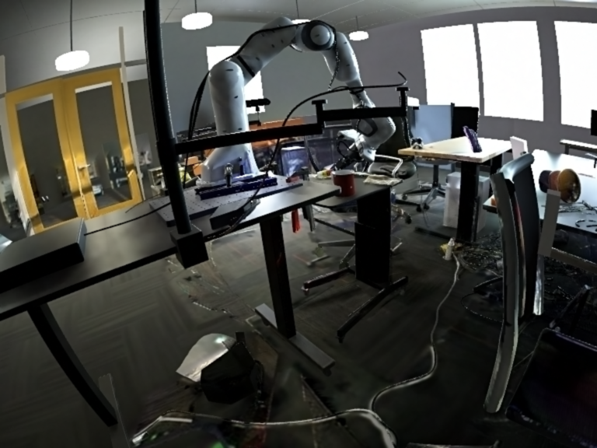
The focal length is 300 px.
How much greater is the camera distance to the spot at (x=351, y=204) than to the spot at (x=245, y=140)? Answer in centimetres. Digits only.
122.2
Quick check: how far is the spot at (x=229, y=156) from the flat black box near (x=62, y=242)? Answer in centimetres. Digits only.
56.0
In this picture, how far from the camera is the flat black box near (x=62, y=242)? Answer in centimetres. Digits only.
56.9
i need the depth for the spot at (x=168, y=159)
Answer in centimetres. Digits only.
54.5
